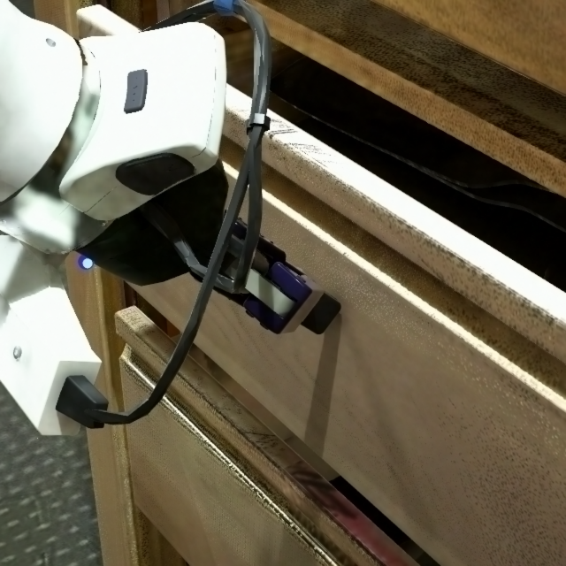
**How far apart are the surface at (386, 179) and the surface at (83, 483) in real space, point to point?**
~82.0 centimeters

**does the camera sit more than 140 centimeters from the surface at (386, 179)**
no

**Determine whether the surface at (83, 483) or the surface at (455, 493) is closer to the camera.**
Closer: the surface at (455, 493)

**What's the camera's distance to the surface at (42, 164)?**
I'd estimate 54.3 centimeters.

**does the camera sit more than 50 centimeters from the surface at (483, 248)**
yes

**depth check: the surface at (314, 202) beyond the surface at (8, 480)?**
no

